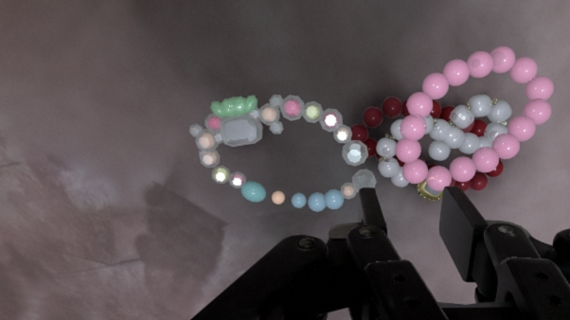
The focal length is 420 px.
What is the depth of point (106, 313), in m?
0.26
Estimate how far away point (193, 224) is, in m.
0.24
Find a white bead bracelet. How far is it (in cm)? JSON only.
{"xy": [477, 105], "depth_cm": 19.4}
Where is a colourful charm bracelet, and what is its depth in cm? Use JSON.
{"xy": [227, 119], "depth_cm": 20.4}
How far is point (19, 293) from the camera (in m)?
0.25
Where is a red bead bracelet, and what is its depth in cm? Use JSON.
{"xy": [393, 105], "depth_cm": 20.1}
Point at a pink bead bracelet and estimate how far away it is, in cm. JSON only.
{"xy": [507, 145], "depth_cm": 19.1}
